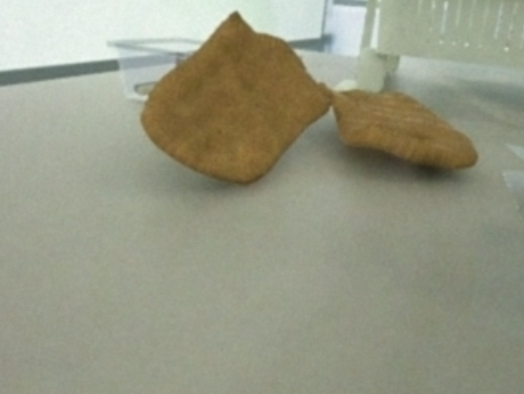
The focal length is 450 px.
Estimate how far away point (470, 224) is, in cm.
19.3
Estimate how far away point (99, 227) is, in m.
0.166
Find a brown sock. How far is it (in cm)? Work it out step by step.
Location: (260, 88)
Opposite edges: (186, 59), (281, 154)
Size in the image = sqrt((281 - 186)^2 + (154 - 59)^2) = 134 px
True size ≈ 7.1 cm
Depth = focal length * true size / size in the image = 450 * 7.1 / 134 = 23.8 cm
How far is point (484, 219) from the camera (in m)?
0.198
